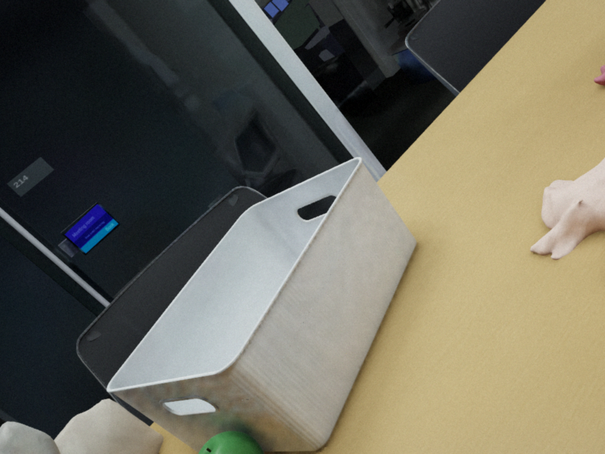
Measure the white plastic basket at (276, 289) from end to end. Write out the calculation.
True size ≈ 42.9 cm
Edges: (190, 447), (386, 197)
Size in pixels = √((386 - 190)² + (447 - 197)²) = 318 px
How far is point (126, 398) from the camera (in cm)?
74.5
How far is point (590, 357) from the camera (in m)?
0.528
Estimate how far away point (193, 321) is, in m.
0.879
